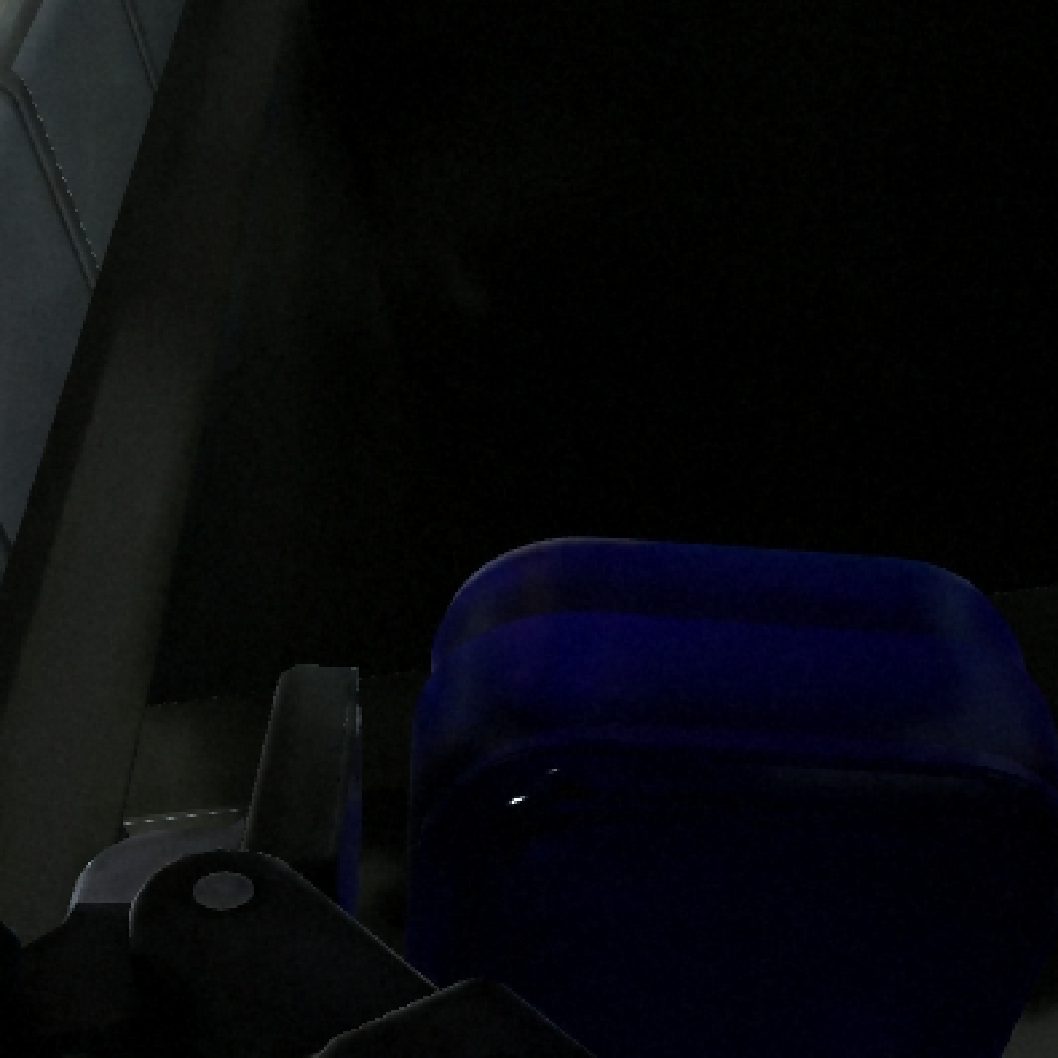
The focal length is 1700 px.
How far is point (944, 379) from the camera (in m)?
0.467
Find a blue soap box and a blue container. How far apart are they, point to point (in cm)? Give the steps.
Blue soap box: at (912, 858), depth ~ 15.6 cm
Blue container: at (665, 569), depth ~ 16.5 cm
Gap in the image plane ~ 3.4 cm
Depth gap = 16.5 - 15.6 = 0.9 cm
Total distance = sqrt(gap in the image plane**2 + depth gap**2) = sqrt(3.4**2 + 0.9**2) = 3.5 cm
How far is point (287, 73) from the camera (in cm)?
36.1
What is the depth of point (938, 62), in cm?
40.6
